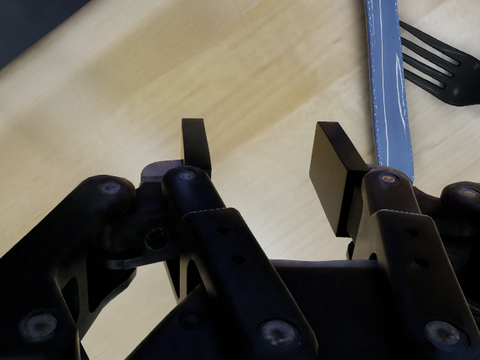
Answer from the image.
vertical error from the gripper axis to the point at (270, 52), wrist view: Up: 1 centimeter
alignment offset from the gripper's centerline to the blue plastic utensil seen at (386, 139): Right: 8 centimeters, down: 3 centimeters
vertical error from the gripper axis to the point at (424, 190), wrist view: Down: 6 centimeters
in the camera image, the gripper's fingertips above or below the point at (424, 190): Above
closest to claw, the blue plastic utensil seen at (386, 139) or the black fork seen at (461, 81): The blue plastic utensil
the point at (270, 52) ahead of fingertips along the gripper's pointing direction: 8 centimeters
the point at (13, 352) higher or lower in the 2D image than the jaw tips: Lower
